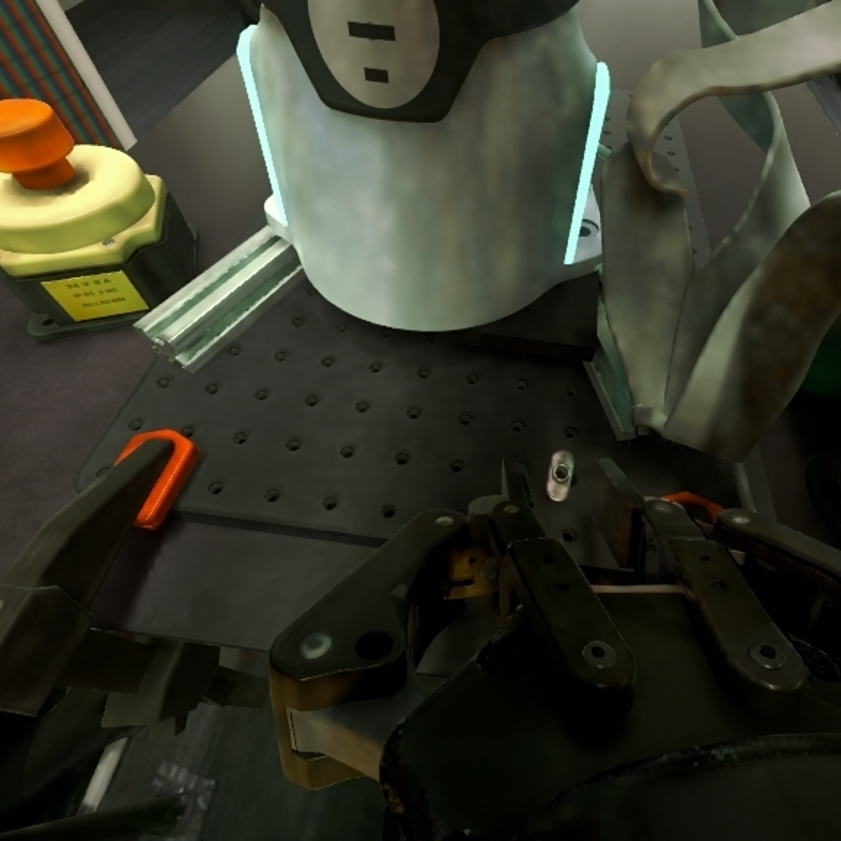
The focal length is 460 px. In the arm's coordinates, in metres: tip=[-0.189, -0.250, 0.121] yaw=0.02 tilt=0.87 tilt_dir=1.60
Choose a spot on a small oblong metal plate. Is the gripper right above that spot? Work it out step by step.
Small oblong metal plate: pixel (554, 484)
Spot straight below the gripper: (544, 512)
Error right in the image ≈ 0.004 m
Error up in the image ≈ 0.013 m
Image right, in the arm's axes = (cos(yaw), sin(yaw)) = (cos(0.02), sin(0.02)) = (1.000, 0.020)
Image up, in the arm's axes = (-sin(yaw), cos(yaw)) = (-0.020, 1.000)
Move = error right × image right + error up × image up = 0.004 × (1.000, 0.020) + 0.013 × (-0.020, 1.000) = (0.004, 0.013) m
Target = tip + move = (-0.189, -0.250) + (0.004, 0.013) = (-0.185, -0.237) m
Distance to move = √(0.004² + 0.013²) = 0.014 m
Lined up (within 0.02 m)? 0.014 < 0.02, so yes
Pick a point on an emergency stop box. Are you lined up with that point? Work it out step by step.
Emergency stop box: pixel (139, 248)
Spot straight below the gripper: (544, 512)
Error right in the image ≈ -0.211 m
Error up in the image ≈ 0.140 m
Image right, in the arm's axes = (cos(yaw), sin(yaw)) = (cos(0.02), sin(0.02)) = (1.000, 0.020)
Image up, in the arm's axes = (-sin(yaw), cos(yaw)) = (-0.020, 1.000)
Move = error right × image right + error up × image up = -0.211 × (1.000, 0.020) + 0.140 × (-0.020, 1.000) = (-0.214, 0.136) m
Target = tip + move = (-0.189, -0.250) + (-0.214, 0.136) = (-0.403, -0.114) m
Distance to move = √((-0.214)² + 0.136²) = 0.254 m
Lined up (within 0.02 m)? 0.254 ≥ 0.02, so no
